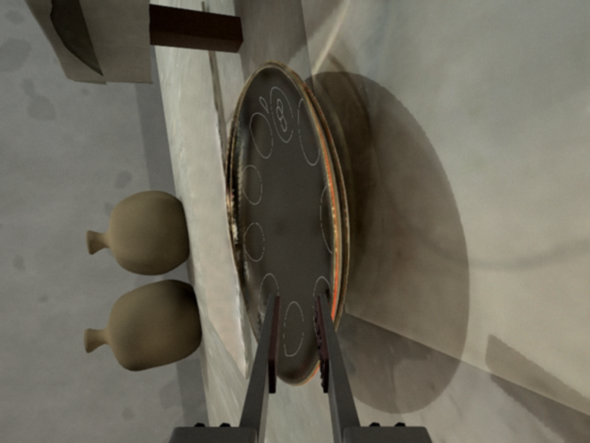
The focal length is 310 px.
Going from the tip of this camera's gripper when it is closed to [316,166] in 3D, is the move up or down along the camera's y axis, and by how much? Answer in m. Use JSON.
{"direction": "up", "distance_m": 0.101}

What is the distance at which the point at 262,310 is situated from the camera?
1.381 feet

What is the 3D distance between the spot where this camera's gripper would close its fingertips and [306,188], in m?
0.137

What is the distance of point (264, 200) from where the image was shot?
421 mm

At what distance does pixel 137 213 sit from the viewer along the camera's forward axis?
1567 millimetres

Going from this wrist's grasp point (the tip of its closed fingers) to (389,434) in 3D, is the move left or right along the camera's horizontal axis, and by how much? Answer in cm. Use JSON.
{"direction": "right", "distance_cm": 2.7}

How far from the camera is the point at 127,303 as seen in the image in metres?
1.615

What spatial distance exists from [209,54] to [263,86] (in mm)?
427

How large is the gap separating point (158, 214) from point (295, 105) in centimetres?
148.3

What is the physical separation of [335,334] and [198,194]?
0.995 meters

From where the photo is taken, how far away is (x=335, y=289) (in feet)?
0.651

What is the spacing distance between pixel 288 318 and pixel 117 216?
1.529 meters

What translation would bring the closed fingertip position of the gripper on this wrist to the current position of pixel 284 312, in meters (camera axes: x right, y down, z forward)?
(-0.014, 0.055, 0.179)

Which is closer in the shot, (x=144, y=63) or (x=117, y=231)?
(x=144, y=63)

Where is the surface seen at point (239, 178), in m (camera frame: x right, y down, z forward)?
(-0.084, -0.064, 0.466)

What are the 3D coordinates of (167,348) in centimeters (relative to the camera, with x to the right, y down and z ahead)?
(-66.7, 66.3, 162.1)

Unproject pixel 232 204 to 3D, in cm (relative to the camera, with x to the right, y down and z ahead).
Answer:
(-9.8, -2.6, 48.4)

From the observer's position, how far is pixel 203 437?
0.092m

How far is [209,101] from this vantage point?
2.327ft

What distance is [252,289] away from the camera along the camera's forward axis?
17.74 inches

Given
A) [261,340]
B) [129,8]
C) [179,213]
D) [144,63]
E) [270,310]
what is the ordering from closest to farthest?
[261,340] → [270,310] → [129,8] → [144,63] → [179,213]

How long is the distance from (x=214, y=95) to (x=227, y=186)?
0.288 meters

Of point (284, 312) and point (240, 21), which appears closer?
point (284, 312)

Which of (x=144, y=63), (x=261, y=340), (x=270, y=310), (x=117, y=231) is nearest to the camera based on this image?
(x=261, y=340)

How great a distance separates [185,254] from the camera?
170.8 cm

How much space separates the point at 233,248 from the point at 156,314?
1322 mm

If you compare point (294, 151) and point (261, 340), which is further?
point (294, 151)
